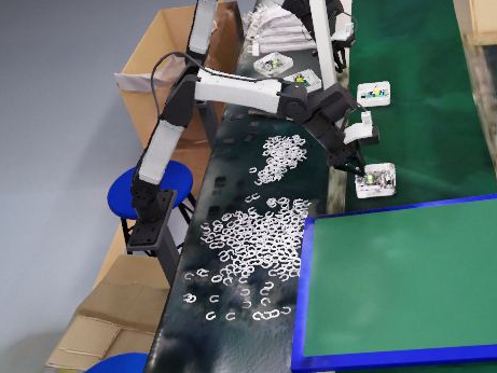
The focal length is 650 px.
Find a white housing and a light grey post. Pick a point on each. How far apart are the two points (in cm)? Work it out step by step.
White housing: at (277, 61), depth ≈ 215.8 cm
Light grey post: at (317, 3), depth ≈ 146.4 cm
Offset in the image plane ≈ 14.1 cm
Depth offset = 215.8 - 146.4 = 69.4 cm
Total distance = √(offset in the image plane² + depth offset²) = √(14.1² + 69.4²) = 70.8 cm
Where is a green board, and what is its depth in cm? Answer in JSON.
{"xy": [469, 251], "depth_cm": 141.6}
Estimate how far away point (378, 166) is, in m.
1.681
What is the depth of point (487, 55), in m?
2.054
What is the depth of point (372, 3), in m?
2.453
